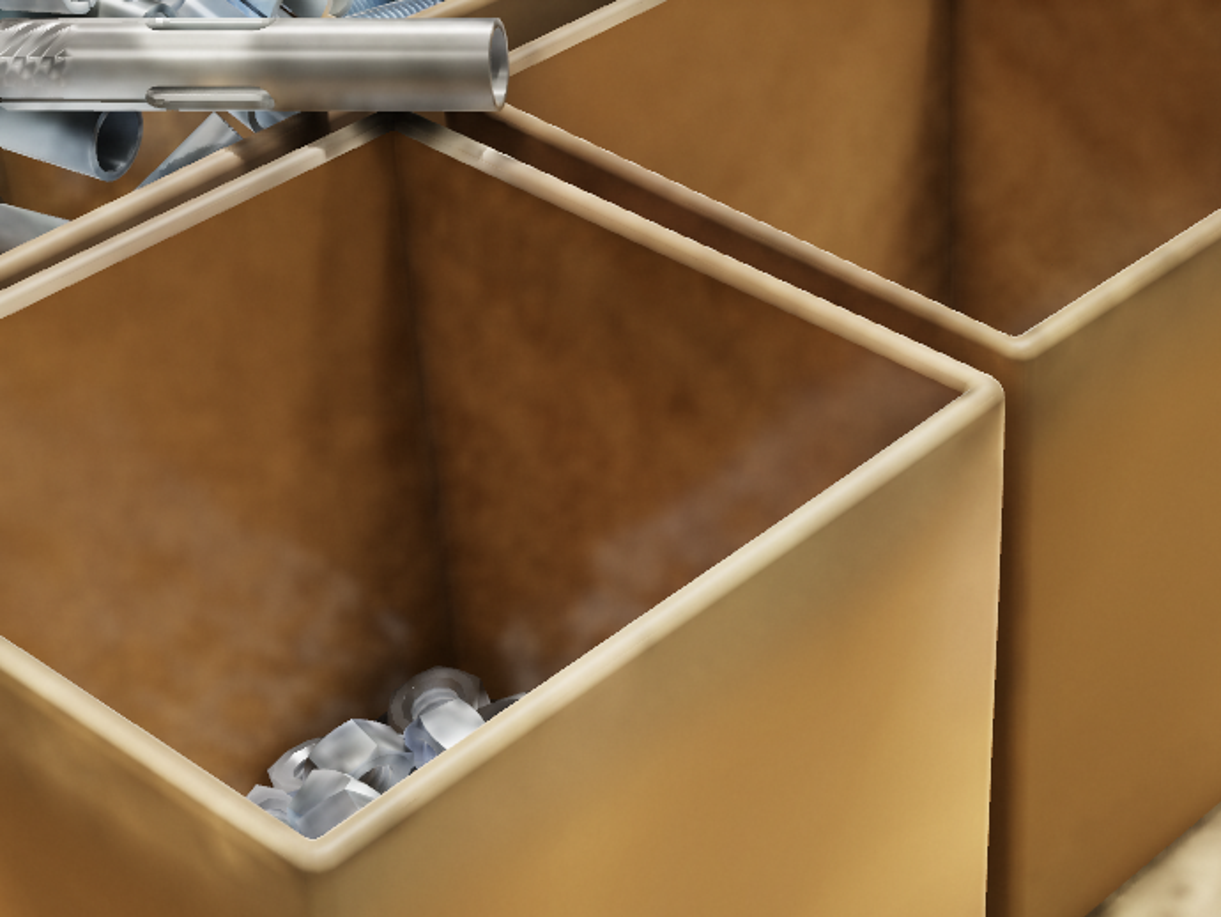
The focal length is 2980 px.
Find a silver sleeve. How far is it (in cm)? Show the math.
Position in the image: (59, 73)
Opposite edges: (254, 17), (254, 111)
Size in the image = 111 - 17 = 94 px
Real size ≈ 1.3 cm
Depth = focal length · real size / size in the image = 2980 · 1.3 / 94 = 41.2 cm
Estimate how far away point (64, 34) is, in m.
0.407
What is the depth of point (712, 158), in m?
0.472
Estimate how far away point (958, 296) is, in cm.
53.8
